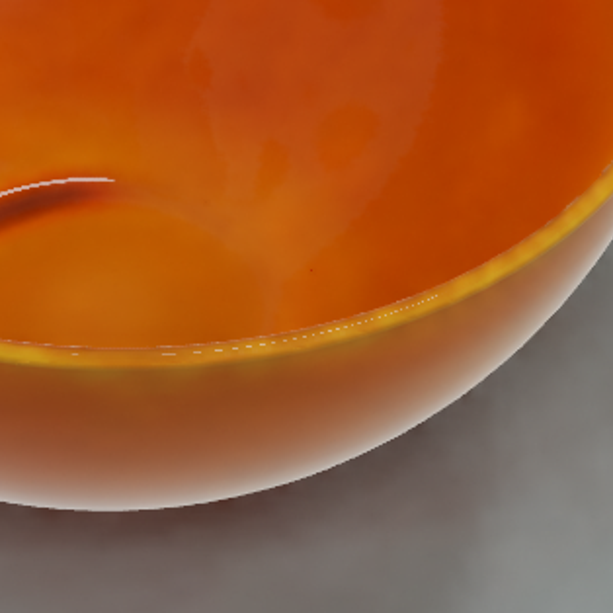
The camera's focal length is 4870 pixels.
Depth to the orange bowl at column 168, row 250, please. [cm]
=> 51.5 centimetres
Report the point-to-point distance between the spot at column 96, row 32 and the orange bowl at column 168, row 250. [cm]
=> 2.7 centimetres
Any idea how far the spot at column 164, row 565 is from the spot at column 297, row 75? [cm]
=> 6.2 centimetres
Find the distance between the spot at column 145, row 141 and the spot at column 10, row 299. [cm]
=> 2.6 centimetres
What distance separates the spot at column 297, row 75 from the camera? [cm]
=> 52.2 centimetres
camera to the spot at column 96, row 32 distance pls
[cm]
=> 52.6 centimetres
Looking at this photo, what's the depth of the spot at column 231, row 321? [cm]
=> 50.7 centimetres
